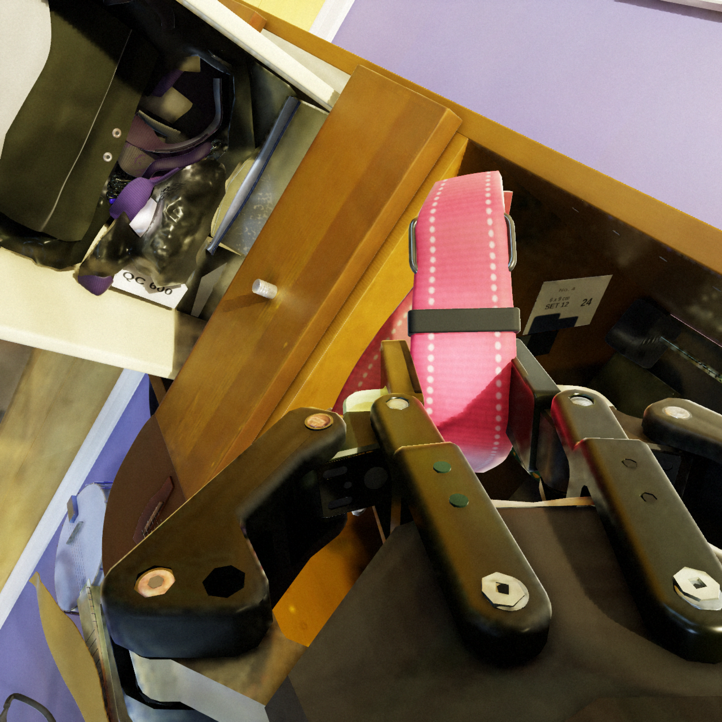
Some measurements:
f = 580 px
1. Okay, how far behind the spot at pixel (174, 651) does the cabinet drawer at (211, 423) sit (cm)?
Around 39.1 centimeters, I think.
2. dist the small card at (555, 310) to the cabinet drawer at (211, 423) (cm)?
approx 31.0 centimeters
3. I need to know if the small card at (555, 310) is closer than 31 centimeters to the camera.
No
4. How far back from the spot at pixel (249, 658) is the spot at pixel (133, 92) along the optical axis (cm)?
The spot at pixel (133, 92) is 43.3 centimeters farther back.
5. Which is further into the scene, the spot at pixel (217, 630) or the spot at pixel (220, 396)?
The spot at pixel (220, 396) lies farther out.
6. I need to know which of the spot at pixel (166, 536) and the spot at pixel (224, 410) is farther from the camera.
I think the spot at pixel (224, 410).
